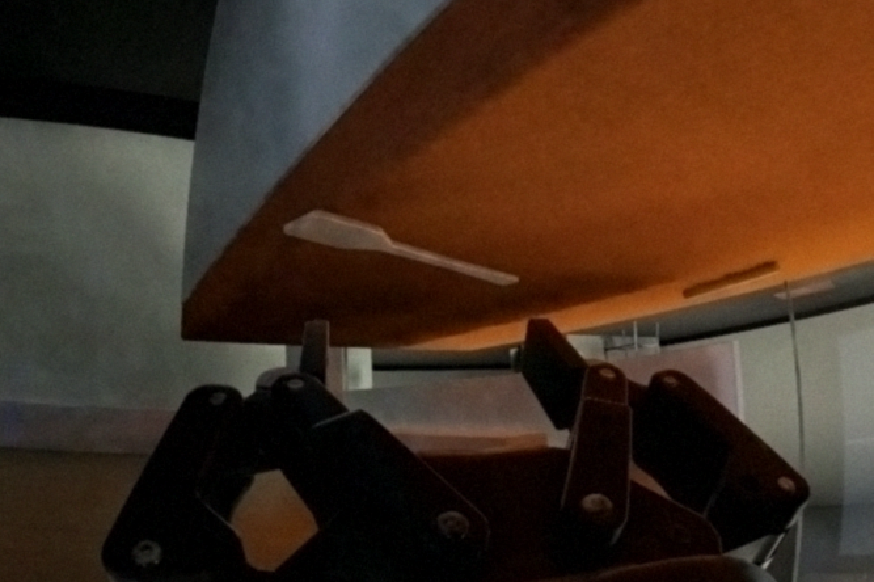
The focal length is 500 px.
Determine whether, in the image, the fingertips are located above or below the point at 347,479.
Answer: Above
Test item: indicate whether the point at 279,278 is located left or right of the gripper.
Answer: Left
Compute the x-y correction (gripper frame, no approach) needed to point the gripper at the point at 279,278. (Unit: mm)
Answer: Left by 62 millimeters, then down by 11 millimeters
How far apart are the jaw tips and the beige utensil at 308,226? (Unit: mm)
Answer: ~57 millimeters
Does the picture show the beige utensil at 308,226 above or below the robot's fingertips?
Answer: Above
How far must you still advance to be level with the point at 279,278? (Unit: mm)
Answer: ~92 millimeters
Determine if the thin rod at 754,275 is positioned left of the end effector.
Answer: No
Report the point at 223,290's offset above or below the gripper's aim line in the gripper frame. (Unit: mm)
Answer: Down by 37 millimeters
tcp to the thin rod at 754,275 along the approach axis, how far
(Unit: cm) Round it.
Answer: ~8 centimeters
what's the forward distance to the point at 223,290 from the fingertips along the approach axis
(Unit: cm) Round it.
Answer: ~15 centimeters
